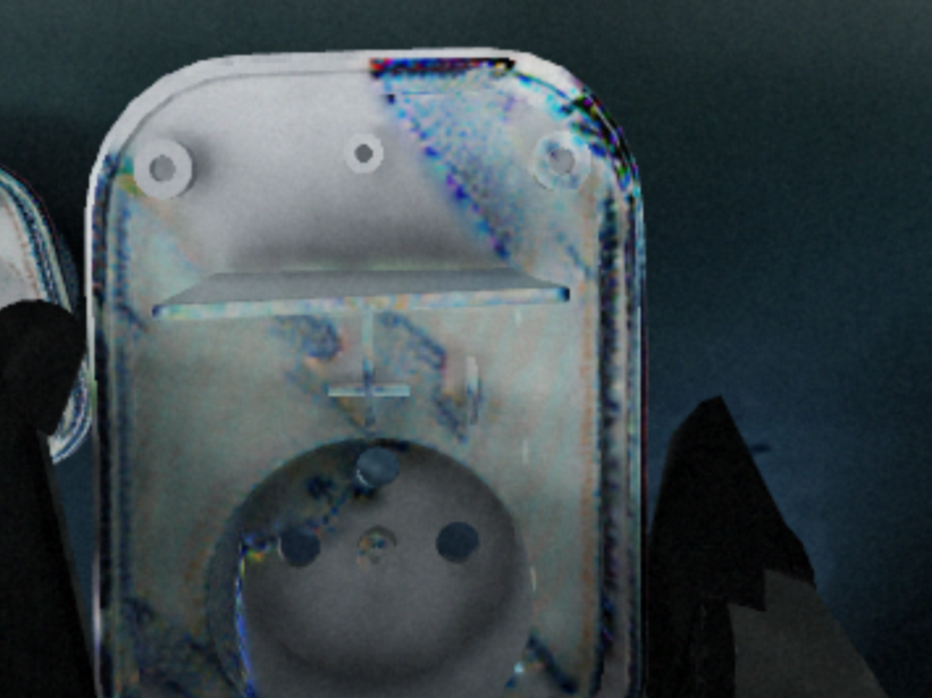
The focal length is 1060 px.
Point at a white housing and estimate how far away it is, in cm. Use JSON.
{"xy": [266, 678], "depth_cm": 12.0}
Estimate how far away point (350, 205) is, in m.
0.109
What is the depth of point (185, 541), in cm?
11.1
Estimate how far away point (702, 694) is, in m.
0.093
